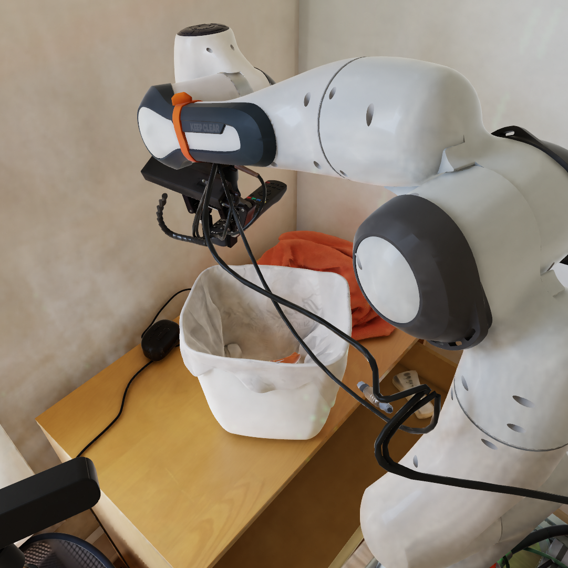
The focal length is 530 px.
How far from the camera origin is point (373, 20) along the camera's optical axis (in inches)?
42.35

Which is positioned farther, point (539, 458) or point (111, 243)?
point (111, 243)

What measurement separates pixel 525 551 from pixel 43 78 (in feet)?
3.617

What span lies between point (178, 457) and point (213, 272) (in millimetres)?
358

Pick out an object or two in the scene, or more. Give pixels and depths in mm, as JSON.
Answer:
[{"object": "white bin", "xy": [234, 402], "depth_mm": 895}]

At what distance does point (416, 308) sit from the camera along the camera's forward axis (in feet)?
1.183

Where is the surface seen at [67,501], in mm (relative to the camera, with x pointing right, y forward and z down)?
(-168, 415, 169)

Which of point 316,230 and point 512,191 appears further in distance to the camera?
point 316,230

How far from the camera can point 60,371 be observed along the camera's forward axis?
1111 mm

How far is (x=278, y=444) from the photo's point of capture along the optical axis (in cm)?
101.0

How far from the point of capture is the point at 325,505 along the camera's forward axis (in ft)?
3.760

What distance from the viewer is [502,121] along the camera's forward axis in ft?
3.264

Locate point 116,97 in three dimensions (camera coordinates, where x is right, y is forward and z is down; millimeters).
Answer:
(-291, 928, -324)

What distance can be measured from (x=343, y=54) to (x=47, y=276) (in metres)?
0.776

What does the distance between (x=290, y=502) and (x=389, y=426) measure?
32.56 inches

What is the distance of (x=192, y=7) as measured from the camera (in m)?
0.966

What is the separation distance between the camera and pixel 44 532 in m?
1.237

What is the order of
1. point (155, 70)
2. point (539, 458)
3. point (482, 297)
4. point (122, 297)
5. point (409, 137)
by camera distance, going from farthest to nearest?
1. point (122, 297)
2. point (155, 70)
3. point (539, 458)
4. point (409, 137)
5. point (482, 297)
